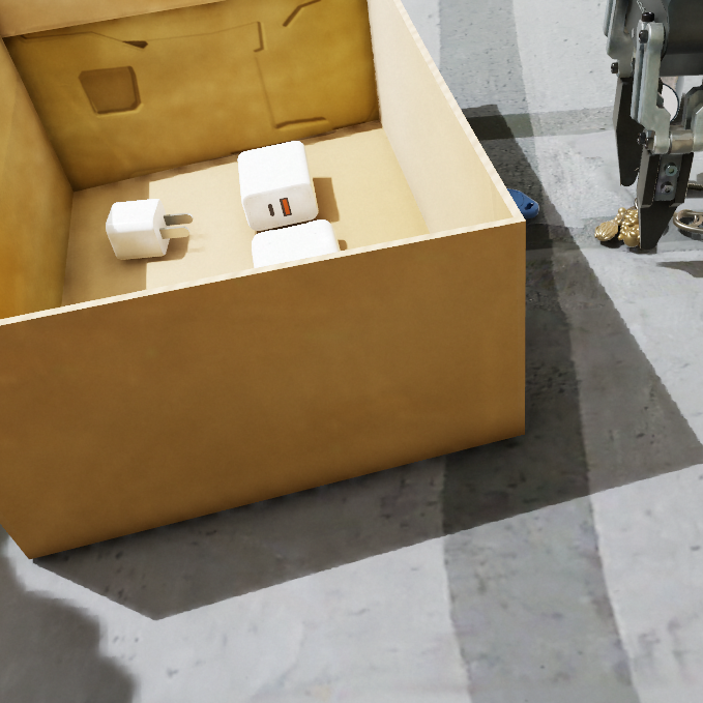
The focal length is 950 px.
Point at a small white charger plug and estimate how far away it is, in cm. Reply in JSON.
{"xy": [145, 235], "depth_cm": 51.7}
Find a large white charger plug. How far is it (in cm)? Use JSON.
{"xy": [267, 172], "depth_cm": 53.0}
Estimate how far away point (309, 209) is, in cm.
53.0
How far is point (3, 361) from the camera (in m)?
0.318
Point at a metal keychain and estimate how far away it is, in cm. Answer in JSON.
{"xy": [694, 228], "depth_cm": 48.9}
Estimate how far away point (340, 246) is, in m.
0.516
